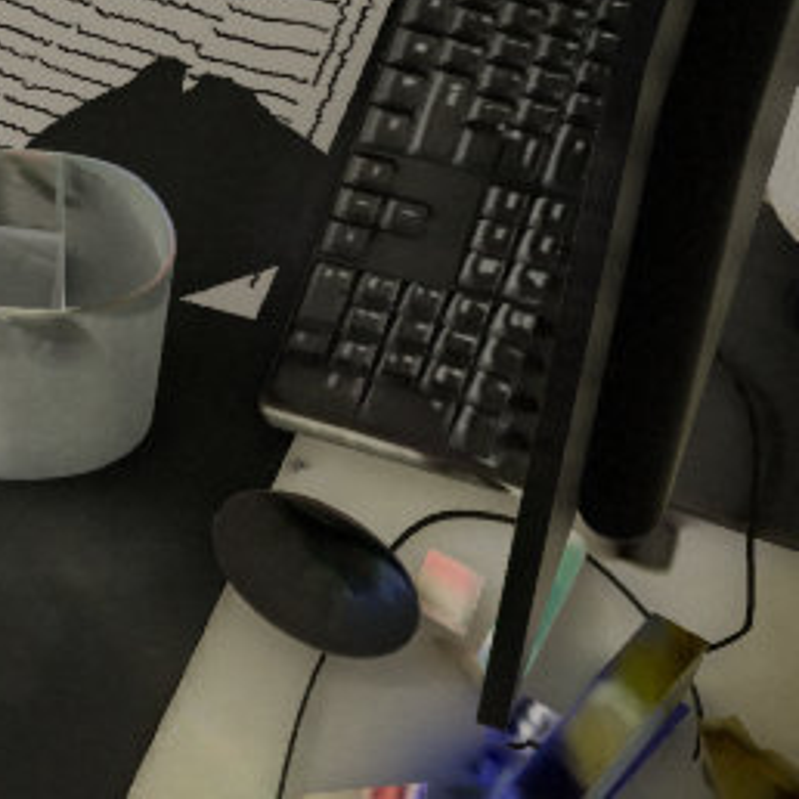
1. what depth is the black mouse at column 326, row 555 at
2.49 meters
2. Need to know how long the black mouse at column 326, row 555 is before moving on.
0.09 meters
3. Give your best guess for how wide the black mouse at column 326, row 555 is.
0.05 meters
